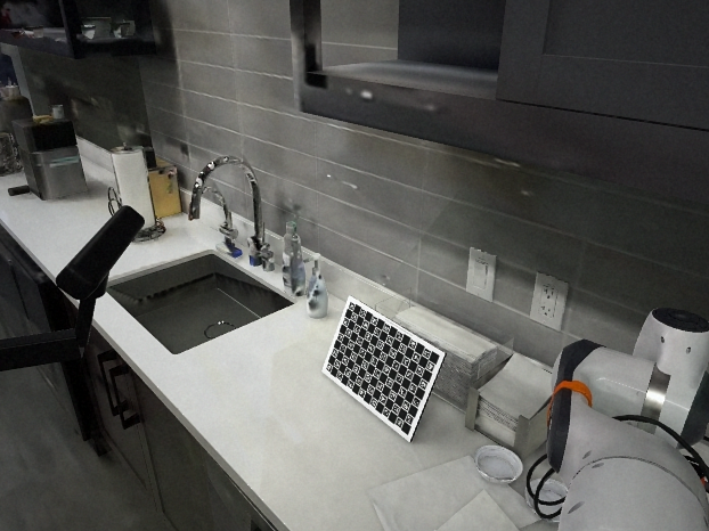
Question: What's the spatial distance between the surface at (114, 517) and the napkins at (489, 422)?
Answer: 5.0 ft

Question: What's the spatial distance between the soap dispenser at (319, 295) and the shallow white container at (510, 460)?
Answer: 2.2 ft

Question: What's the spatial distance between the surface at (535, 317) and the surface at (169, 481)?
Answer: 3.8 ft

